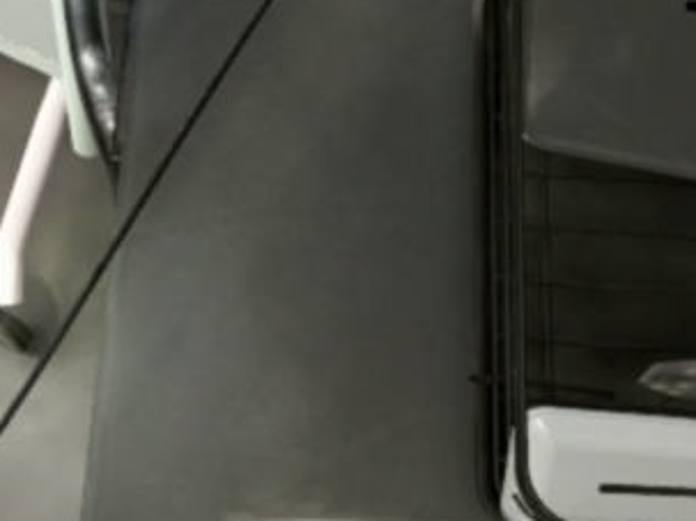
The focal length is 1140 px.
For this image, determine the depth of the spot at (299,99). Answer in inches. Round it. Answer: Approx. 23 in
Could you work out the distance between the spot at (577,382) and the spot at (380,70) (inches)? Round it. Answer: Approx. 8 in
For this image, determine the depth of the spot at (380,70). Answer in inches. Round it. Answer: Approx. 24 in
